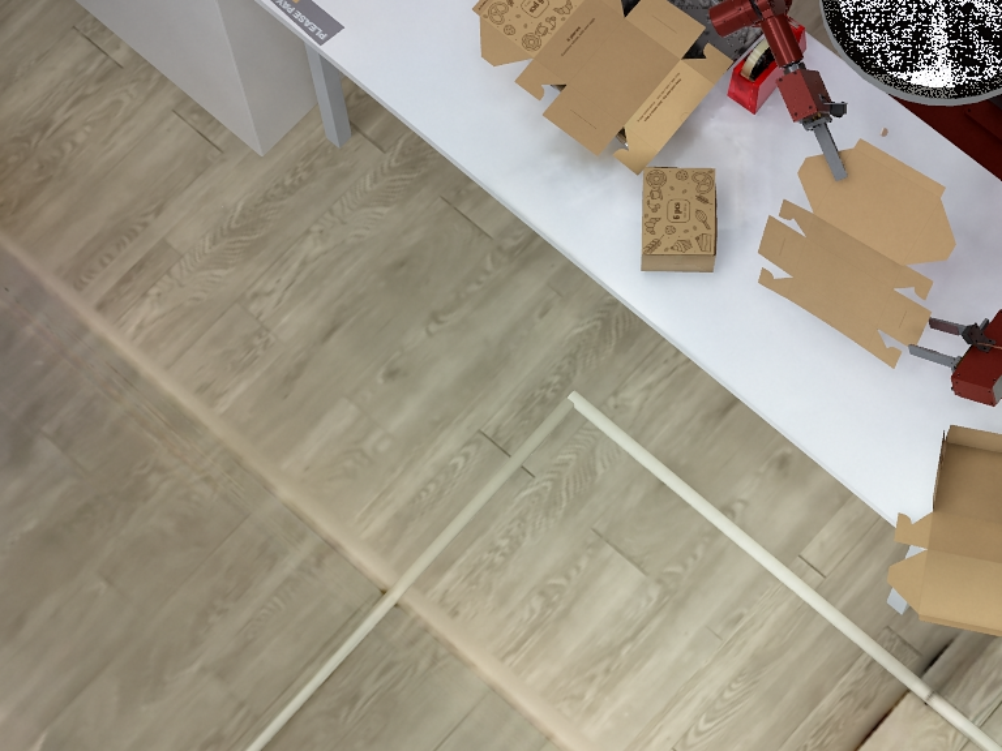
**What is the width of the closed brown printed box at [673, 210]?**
About 0.13 m.

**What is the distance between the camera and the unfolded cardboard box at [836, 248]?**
It's about 4.03 m away.

